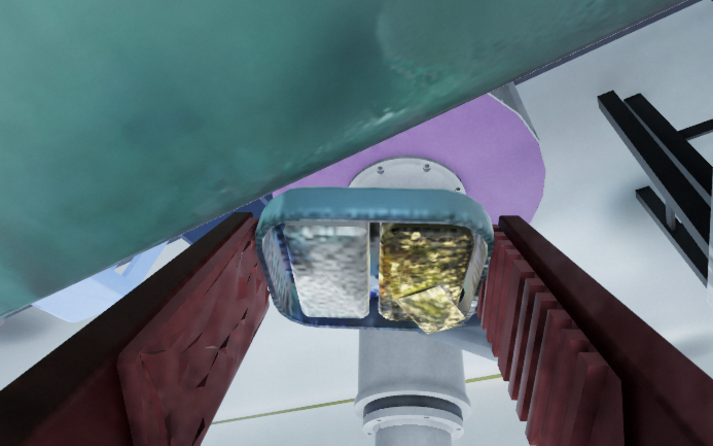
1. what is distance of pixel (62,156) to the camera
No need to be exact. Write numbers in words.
Twenty-two centimetres
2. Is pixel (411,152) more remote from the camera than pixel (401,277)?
Yes
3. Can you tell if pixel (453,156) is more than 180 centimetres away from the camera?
No
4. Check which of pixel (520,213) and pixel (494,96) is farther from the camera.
Pixel (520,213)
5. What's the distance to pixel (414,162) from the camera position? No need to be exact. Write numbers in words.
Seventy-three centimetres
